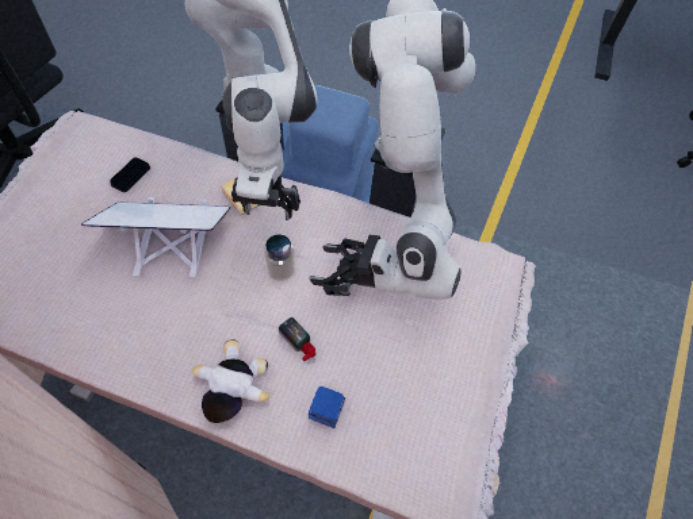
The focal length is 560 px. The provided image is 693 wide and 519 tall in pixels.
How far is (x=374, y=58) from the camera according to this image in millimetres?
1001

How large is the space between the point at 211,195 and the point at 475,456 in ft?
3.077

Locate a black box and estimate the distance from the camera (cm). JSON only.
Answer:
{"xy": [134, 166], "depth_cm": 153.1}

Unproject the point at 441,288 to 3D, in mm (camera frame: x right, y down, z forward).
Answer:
(200, 61, 1168)

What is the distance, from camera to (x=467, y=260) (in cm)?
144.8

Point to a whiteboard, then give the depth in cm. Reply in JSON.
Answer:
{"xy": [209, 214], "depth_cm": 137.3}

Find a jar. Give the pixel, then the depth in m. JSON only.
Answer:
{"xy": [286, 270], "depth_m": 1.350}

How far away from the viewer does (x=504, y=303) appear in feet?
4.544

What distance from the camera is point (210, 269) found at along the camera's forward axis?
1.397 metres

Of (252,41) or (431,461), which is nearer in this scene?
(431,461)

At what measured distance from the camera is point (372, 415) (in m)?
1.222

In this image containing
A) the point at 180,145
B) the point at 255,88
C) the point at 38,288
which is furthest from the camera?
the point at 180,145

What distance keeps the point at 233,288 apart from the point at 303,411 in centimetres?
35.5

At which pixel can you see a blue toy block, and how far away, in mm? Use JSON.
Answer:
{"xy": [321, 410], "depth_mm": 1164}

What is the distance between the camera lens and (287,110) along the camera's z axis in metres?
1.085

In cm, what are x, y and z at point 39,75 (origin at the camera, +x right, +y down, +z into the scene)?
(-116.5, -70.2, 211.5)

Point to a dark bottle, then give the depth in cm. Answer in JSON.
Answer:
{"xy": [290, 337], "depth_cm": 126.5}

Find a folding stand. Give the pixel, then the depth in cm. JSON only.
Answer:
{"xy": [196, 248], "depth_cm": 141.6}

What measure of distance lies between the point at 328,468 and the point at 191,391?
34.5 centimetres

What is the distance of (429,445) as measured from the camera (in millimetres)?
1194

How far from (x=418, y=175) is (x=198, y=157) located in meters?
0.728

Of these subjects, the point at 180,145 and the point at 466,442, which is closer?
the point at 466,442

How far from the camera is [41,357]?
1256 millimetres
